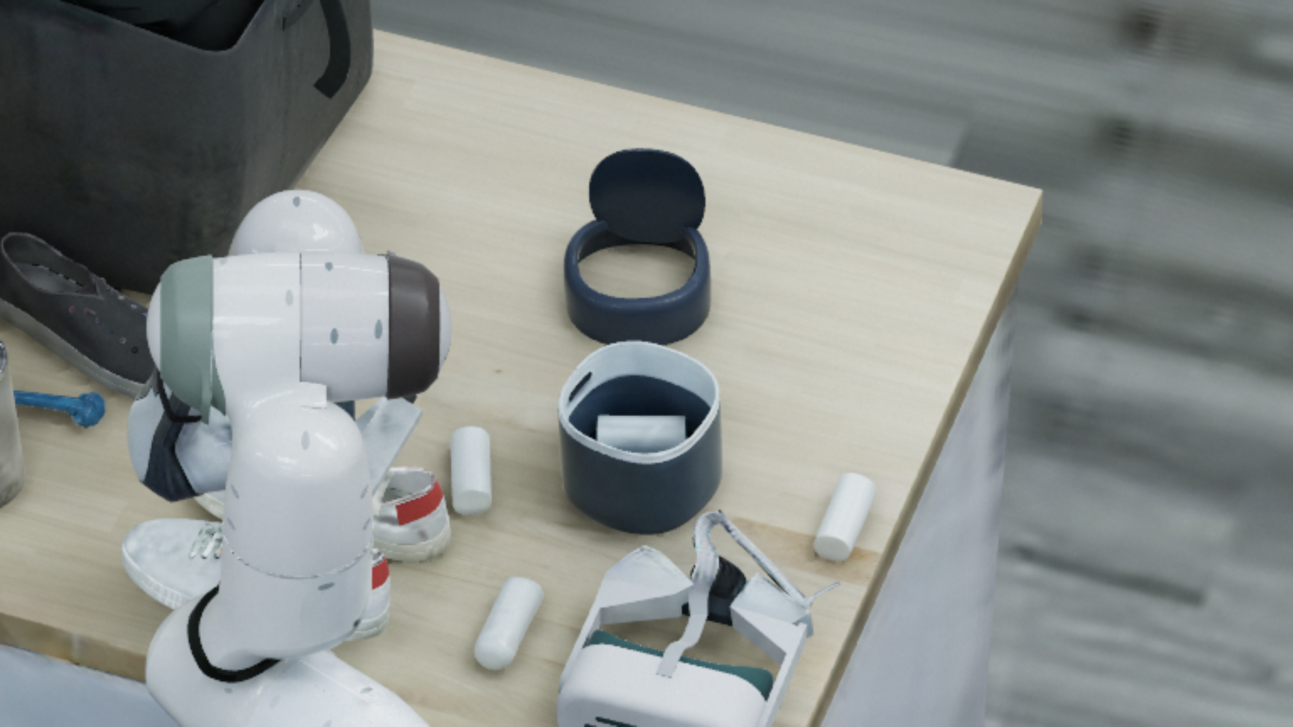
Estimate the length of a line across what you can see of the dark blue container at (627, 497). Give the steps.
True size ~ 17.2 cm
Opposite edges: (639, 342), (639, 534)
Size in the image = 534 - 342 = 192 px
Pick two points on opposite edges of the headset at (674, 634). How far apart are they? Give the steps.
True size ~ 18.9 cm
Opposite edges: (596, 597), (786, 688)
Size in the image = sqrt((786 - 596)**2 + (688 - 597)**2) = 211 px
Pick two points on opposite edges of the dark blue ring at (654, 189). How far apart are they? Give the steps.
True size ~ 12.7 cm
Opposite edges: (567, 246), (706, 246)
Size in the image = 706 - 567 = 139 px
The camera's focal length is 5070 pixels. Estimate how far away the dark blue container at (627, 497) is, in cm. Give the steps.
Distance from the camera = focal length * true size / size in the image = 5070 * 17.2 / 192 = 454.2 cm
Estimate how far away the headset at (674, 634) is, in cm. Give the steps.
Distance from the camera = focal length * true size / size in the image = 5070 * 18.9 / 211 = 454.1 cm
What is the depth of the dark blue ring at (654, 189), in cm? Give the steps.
Distance from the camera = focal length * true size / size in the image = 5070 * 12.7 / 139 = 463.2 cm
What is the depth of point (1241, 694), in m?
5.456
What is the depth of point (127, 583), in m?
4.426
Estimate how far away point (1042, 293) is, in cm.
588.7
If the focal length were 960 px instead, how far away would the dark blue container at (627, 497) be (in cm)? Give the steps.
Distance from the camera = focal length * true size / size in the image = 960 * 17.2 / 192 = 86.0 cm
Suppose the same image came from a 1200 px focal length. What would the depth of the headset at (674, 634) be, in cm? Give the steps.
Distance from the camera = focal length * true size / size in the image = 1200 * 18.9 / 211 = 107.5 cm
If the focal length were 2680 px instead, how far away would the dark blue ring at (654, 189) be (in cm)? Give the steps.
Distance from the camera = focal length * true size / size in the image = 2680 * 12.7 / 139 = 244.9 cm
